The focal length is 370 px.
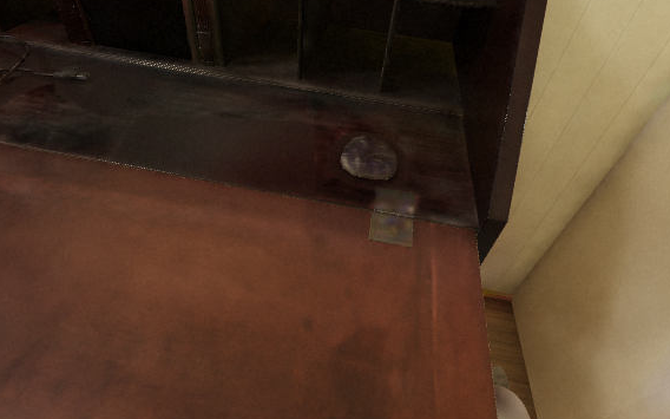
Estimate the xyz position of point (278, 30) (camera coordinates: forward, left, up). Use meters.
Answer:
(0.681, 0.104, 0.331)

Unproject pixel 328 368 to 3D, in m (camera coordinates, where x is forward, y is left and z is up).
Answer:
(0.269, 0.005, -0.116)

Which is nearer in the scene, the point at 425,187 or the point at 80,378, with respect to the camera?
the point at 80,378

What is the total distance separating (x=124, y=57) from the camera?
1.812ft

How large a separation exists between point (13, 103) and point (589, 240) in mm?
1151

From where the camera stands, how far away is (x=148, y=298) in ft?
0.961

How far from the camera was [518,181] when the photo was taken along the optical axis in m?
0.957

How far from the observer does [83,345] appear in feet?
0.866

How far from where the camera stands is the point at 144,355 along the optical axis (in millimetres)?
263

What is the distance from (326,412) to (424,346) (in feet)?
0.293

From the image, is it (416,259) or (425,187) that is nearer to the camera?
(416,259)

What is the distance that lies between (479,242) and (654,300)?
57.5 cm

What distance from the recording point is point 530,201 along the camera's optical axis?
3.264ft

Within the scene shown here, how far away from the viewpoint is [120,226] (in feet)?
1.108

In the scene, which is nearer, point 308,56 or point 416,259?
point 416,259

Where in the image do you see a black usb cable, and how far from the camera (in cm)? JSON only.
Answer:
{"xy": [78, 73], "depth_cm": 50.2}

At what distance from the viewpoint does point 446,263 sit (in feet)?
1.123

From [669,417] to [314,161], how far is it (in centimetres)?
74.9
